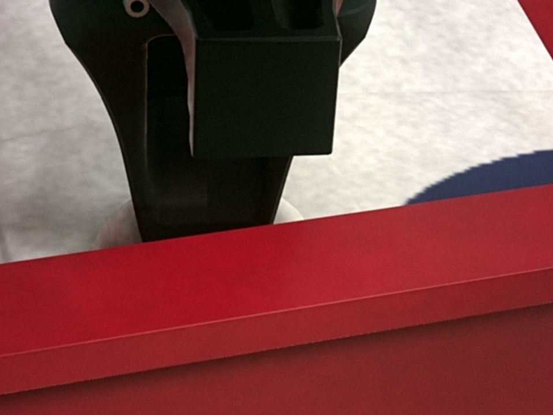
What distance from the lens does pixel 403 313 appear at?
282 mm

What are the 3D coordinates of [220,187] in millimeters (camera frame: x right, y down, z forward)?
(-11, -4, 328)

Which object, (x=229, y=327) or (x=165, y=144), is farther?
(x=165, y=144)

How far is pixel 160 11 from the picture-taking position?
25.0 centimetres

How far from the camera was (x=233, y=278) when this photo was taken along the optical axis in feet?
0.914

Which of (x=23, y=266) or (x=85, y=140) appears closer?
(x=23, y=266)

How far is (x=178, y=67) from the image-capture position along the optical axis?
1.021ft

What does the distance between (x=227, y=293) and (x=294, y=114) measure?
0.046 metres

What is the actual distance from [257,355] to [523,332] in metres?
0.051

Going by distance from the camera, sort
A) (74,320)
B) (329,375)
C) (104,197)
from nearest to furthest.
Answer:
(74,320), (329,375), (104,197)

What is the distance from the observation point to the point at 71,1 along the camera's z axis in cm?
28.4

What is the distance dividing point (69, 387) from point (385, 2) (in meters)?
0.186

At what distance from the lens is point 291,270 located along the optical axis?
0.281 metres

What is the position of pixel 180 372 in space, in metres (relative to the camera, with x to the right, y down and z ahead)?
(-0.016, 0.028, 0.293)

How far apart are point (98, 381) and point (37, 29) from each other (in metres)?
0.145

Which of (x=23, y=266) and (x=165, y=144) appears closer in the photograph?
(x=23, y=266)

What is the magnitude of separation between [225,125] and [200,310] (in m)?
0.043

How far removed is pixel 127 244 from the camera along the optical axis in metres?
0.343

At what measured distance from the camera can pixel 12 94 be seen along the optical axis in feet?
1.298

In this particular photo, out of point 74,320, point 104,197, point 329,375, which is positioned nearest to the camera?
point 74,320

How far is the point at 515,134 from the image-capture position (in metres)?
0.413

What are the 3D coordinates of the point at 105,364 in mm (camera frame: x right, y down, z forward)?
(-26, 24, 268)

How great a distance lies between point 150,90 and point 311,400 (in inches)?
2.47
